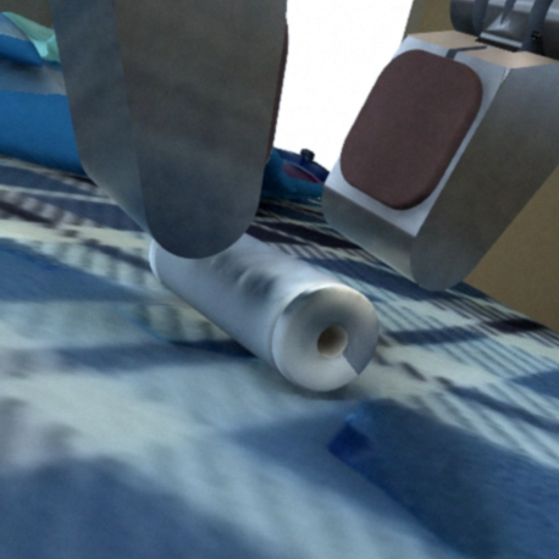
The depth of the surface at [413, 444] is 137 millimetres.
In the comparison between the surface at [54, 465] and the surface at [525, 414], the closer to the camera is the surface at [54, 465].
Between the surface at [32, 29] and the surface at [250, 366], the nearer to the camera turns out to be the surface at [250, 366].
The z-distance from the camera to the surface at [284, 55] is 135 millimetres.
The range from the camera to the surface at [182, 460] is 107 millimetres.
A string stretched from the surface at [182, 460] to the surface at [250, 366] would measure 51 millimetres.
